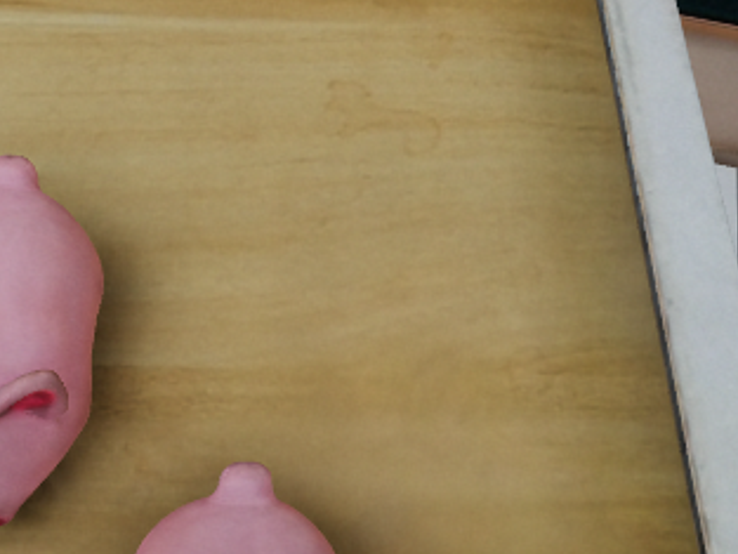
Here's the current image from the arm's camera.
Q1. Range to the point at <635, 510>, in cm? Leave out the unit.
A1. 13.4

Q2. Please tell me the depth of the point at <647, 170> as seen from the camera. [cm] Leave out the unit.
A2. 13.0

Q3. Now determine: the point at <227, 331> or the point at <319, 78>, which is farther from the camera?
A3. point at <319, 78>

